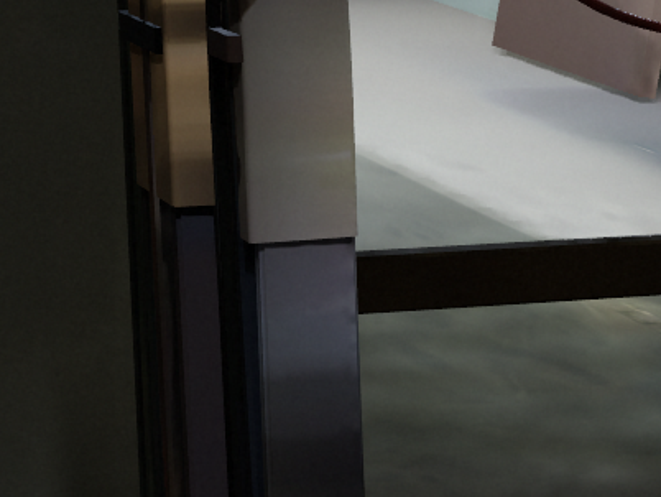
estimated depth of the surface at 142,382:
2.5 meters
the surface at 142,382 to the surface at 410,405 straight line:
0.8 meters
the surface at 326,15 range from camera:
2.3 meters
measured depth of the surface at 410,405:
3.3 meters
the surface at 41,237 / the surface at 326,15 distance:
0.4 meters
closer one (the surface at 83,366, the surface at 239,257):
the surface at 239,257
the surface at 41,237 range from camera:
2.7 meters
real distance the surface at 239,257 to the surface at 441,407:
1.0 meters
